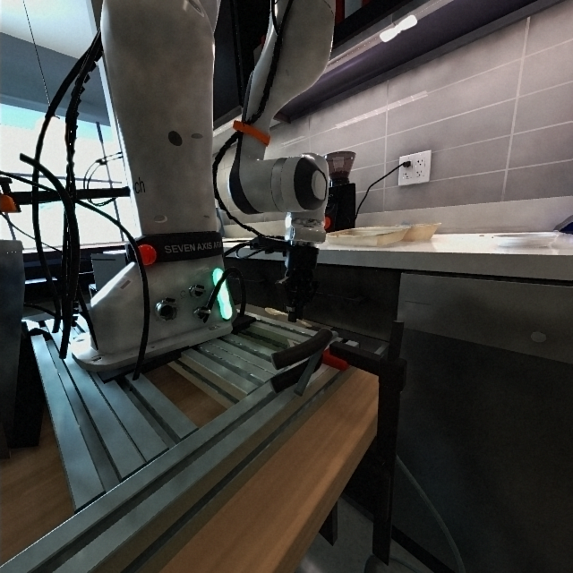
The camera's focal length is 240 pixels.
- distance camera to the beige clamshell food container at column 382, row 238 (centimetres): 60.6
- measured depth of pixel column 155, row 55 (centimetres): 22.3
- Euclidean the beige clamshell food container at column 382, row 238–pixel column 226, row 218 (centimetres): 157.2
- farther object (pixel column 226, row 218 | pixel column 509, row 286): pixel column 226, row 218
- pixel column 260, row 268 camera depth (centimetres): 85.0
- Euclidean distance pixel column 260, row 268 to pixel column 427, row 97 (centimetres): 89.2
